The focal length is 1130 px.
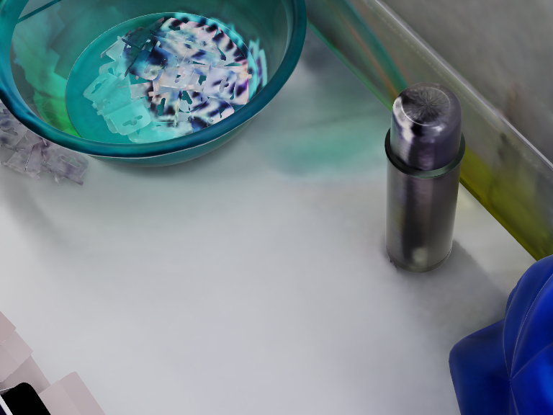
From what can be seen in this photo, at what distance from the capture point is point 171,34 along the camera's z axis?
1338mm

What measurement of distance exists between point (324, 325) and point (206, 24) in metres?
0.421

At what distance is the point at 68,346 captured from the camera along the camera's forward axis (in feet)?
3.738

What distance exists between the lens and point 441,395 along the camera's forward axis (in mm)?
1082

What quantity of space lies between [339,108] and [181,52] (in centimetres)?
19.6

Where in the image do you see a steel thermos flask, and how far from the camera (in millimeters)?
(430,219), 1067 millimeters

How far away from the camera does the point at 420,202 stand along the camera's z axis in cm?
104.2

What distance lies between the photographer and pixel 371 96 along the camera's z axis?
4.207ft

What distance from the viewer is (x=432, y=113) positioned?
97.0 centimetres

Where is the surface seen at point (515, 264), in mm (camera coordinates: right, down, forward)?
(244, 58, 1153)

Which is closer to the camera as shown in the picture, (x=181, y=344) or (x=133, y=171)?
(x=181, y=344)

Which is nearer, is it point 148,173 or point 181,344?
point 181,344

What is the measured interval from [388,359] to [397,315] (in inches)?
1.94

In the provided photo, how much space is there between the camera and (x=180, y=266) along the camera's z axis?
46.47 inches

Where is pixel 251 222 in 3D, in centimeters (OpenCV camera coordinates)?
(-2.6, 1.6, 120.3)

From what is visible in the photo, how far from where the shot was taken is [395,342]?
111.5 cm

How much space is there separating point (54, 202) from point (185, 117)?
0.571ft

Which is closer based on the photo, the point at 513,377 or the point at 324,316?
the point at 513,377
